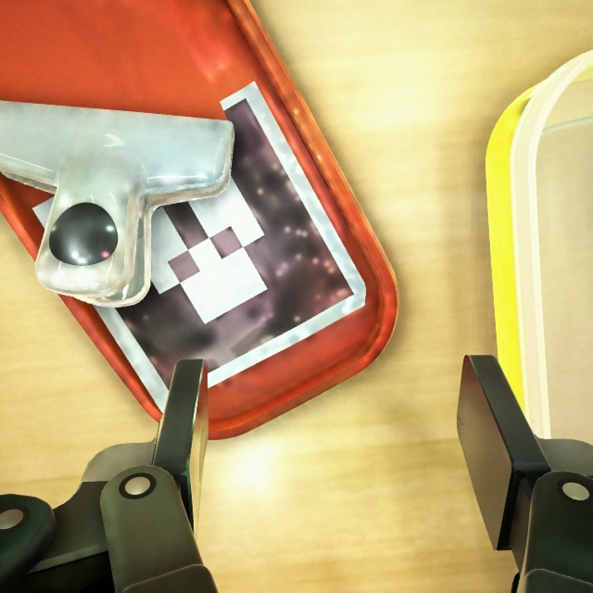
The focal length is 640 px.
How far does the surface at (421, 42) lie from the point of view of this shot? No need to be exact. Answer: 24cm
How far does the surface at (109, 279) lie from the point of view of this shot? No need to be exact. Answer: 21cm
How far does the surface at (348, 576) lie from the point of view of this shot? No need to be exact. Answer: 29cm
